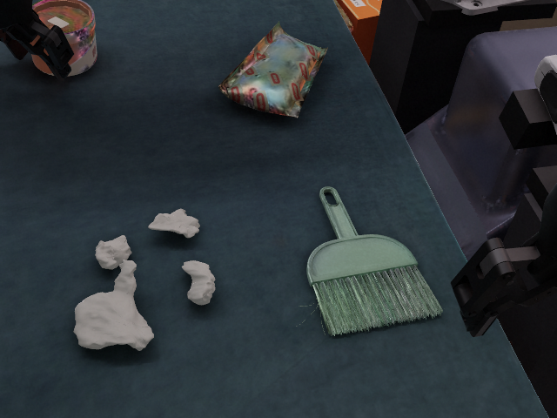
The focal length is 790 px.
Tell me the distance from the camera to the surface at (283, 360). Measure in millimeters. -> ~748 millimetres
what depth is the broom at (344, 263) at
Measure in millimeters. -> ~826 millimetres
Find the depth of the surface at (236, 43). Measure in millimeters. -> ~1091 millimetres
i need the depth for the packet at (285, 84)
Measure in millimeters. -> ~983 millimetres
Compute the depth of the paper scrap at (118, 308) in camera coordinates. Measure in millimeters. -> ~738 millimetres
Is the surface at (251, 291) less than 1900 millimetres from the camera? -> yes
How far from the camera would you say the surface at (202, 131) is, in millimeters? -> ~960 millimetres
